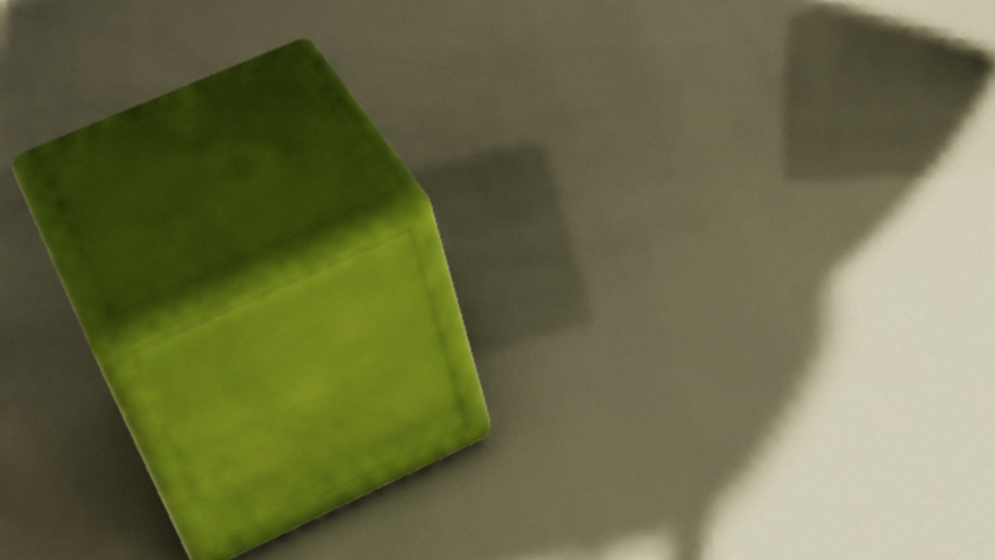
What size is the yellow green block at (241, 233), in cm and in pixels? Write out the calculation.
Physical span ≈ 7.2 cm
Opposite edges: (175, 90), (361, 495)
Span in pixels = sqrt((361 - 175)^2 + (495 - 90)^2) = 446 px
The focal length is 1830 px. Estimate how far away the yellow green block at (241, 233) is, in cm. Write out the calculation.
Depth = focal length * physical span / span in pixels = 1830 * 7.2 / 446 = 29.5 cm
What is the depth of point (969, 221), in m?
0.322
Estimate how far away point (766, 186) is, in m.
0.338
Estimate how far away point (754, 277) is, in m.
0.320
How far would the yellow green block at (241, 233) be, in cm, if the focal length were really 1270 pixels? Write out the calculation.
Depth = focal length * physical span / span in pixels = 1270 * 7.2 / 446 = 20.5 cm
